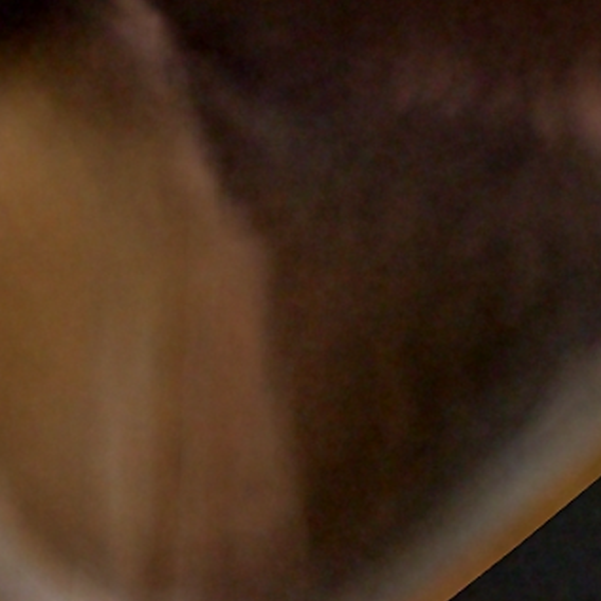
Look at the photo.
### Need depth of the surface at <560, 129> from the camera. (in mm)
93 mm or so.

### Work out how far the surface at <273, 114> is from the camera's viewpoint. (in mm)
That's 113 mm.

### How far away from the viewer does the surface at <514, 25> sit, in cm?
About 9.9 cm.

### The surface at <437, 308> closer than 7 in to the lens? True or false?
true

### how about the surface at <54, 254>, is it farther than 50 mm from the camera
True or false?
true

